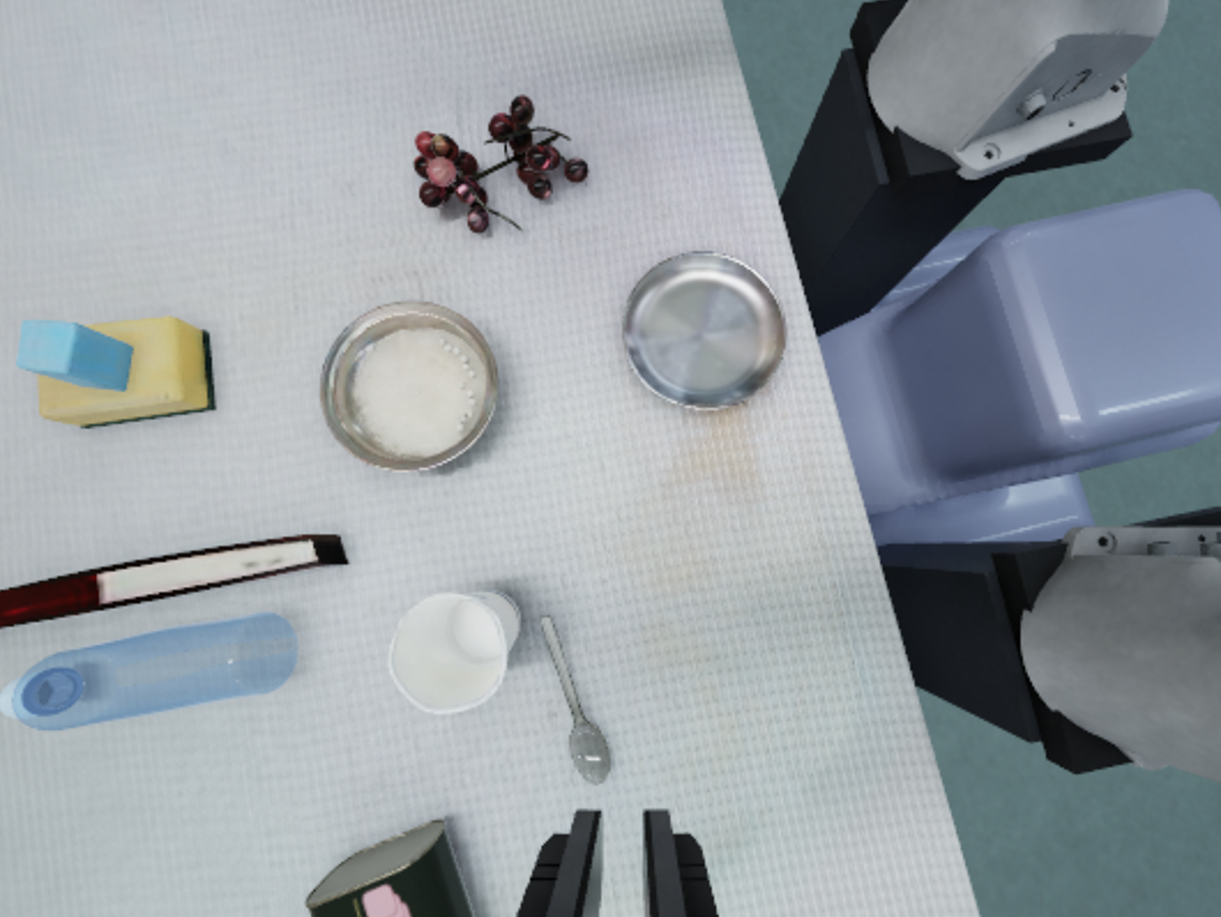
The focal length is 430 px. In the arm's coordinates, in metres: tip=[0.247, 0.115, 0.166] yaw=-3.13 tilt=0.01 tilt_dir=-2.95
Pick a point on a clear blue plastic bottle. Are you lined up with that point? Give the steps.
Clear blue plastic bottle: at (139, 662)
Going straight down, the gripper lands at: (629, 642)
Offset right in the picture: about -0.333 m
Offset up in the picture: about -0.001 m
Picture right, in the arm's axes = (cos(yaw), sin(yaw)) = (cos(-3.13), sin(-3.13)) = (-1.000, -0.012)
Picture up, in the arm's axes = (-sin(yaw), cos(yaw)) = (0.012, -1.000)
Move = offset right * picture right + offset up * picture up = -0.333 * (-1.000, -0.012) + (-0.001) * (0.012, -1.000) = (0.333, 0.005) m
New position = tip + move = (0.247, 0.115) + (0.333, 0.005) = (0.580, 0.120) m
Distance to move = sqrt(0.333^2 + 0.005^2) = 0.333 m
Lined up (within 0.02 m)? 0.333 >= 0.02, so no
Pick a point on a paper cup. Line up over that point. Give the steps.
Paper cup: at (464, 664)
Going straight down, the gripper lands at: (629, 642)
Offset right in the picture: about -0.126 m
Offset up in the picture: about -0.013 m
Picture right, in the arm's axes = (cos(yaw), sin(yaw)) = (cos(-3.13), sin(-3.13)) = (-1.000, -0.012)
Picture up, in the arm's axes = (-sin(yaw), cos(yaw)) = (0.012, -1.000)
Move = offset right * picture right + offset up * picture up = -0.126 * (-1.000, -0.012) + (-0.013) * (0.012, -1.000) = (0.126, 0.015) m
New position = tip + move = (0.247, 0.115) + (0.126, 0.015) = (0.373, 0.130) m
Distance to move = sqrt(0.126^2 + 0.015^2) = 0.127 m
Lined up already (within 0.02 m)? 0.127 >= 0.02, so no
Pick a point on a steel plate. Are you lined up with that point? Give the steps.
Steel plate: at (694, 328)
Going straight down, the gripper lands at: (629, 642)
Offset right in the picture: about 0.056 m
Offset up in the picture: about 0.268 m
Picture right, in the arm's axes = (cos(yaw), sin(yaw)) = (cos(-3.13), sin(-3.13)) = (-1.000, -0.012)
Picture up, in the arm's axes = (-sin(yaw), cos(yaw)) = (0.012, -1.000)
Move = offset right * picture right + offset up * picture up = 0.056 * (-1.000, -0.012) + 0.268 * (0.012, -1.000) = (-0.053, -0.269) m
New position = tip + move = (0.247, 0.115) + (-0.053, -0.269) = (0.194, -0.154) m
Distance to move = sqrt((-0.053)^2 + (-0.269)^2) = 0.274 m
Lined up (within 0.02 m)? 0.274 >= 0.02, so no
